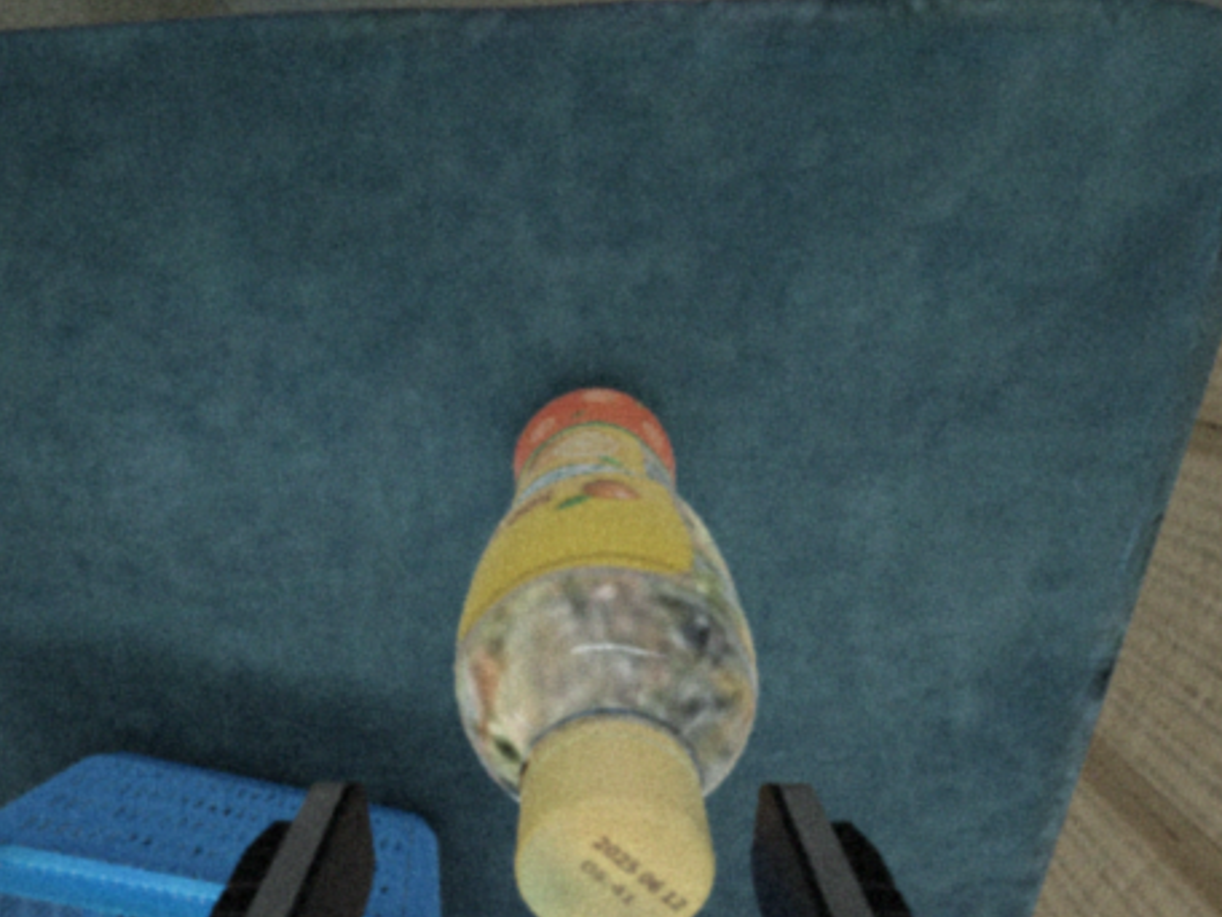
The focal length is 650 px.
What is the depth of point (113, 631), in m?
0.34
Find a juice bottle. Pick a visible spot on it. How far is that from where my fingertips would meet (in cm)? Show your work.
Where the fingertips would meet: pixel (562, 830), depth ≈ 10.4 cm
Juice bottle: pixel (636, 580), depth ≈ 12.3 cm
Forward = object depth − fingertip depth = 12.3 − 10.4 = 1.9 cm
Right of the fingertips ≈ 1.4 cm
Down from the fingertips ≈ -3.8 cm
Total distance = √(forward² + right² + down²) = √(1.9² + 1.4² + (-3.8)²) = 4.5 cm
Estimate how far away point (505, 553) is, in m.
0.14
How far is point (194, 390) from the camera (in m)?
0.29
